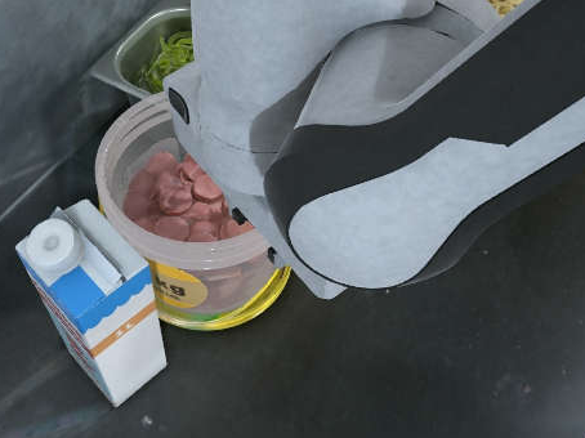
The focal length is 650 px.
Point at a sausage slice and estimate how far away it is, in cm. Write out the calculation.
Pixel: (168, 199)
Endpoints: (159, 200), (191, 200)
Apparent span = 191 - 159 = 32 px
Actual span ≈ 3.3 cm
Depth = focal length * actual span / apparent span = 650 * 3.3 / 32 = 67.0 cm
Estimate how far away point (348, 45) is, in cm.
33.3
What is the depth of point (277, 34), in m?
0.331
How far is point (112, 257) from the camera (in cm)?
46.9
